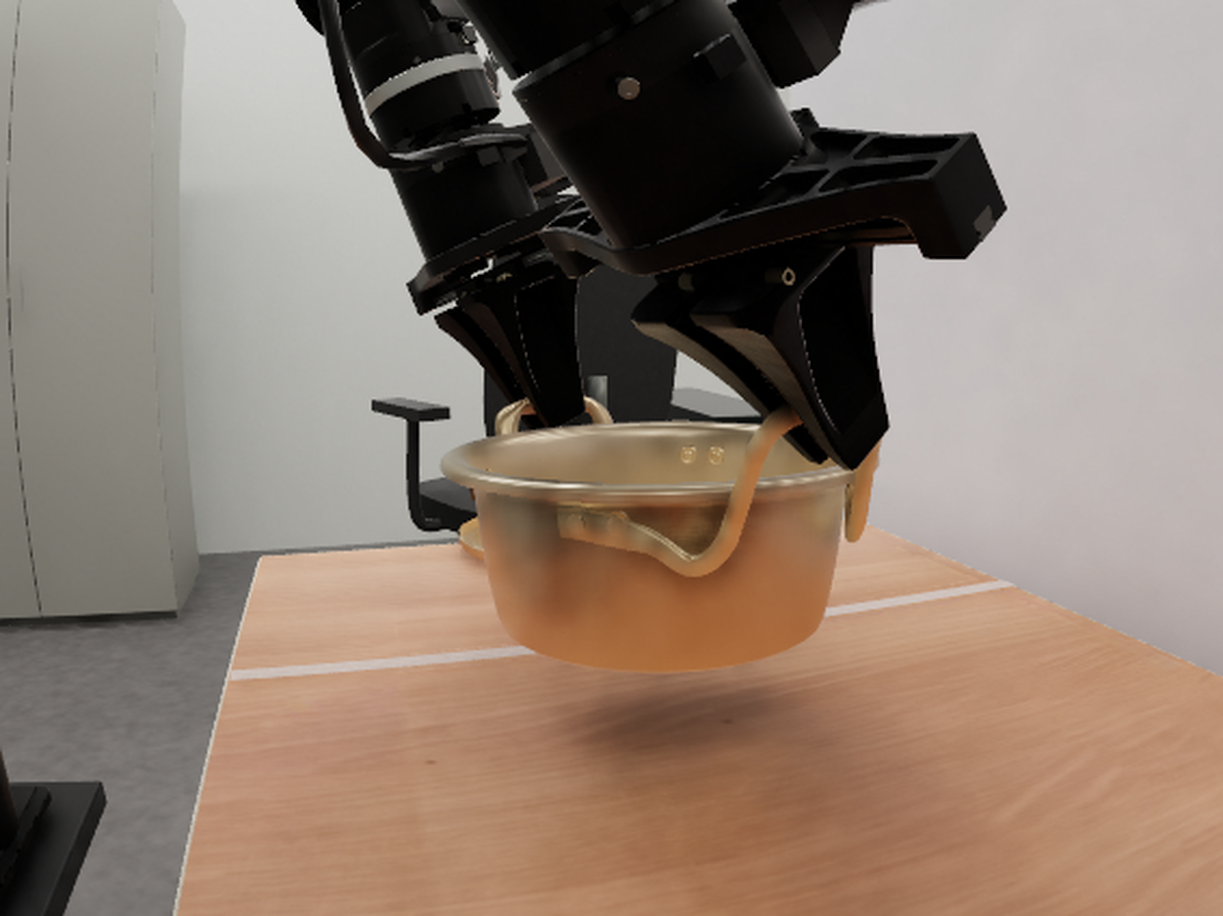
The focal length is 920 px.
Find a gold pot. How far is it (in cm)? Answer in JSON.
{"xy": [562, 551], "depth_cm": 29.4}
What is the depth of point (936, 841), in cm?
26.9
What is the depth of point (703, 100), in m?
0.193
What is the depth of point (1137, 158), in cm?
40.6
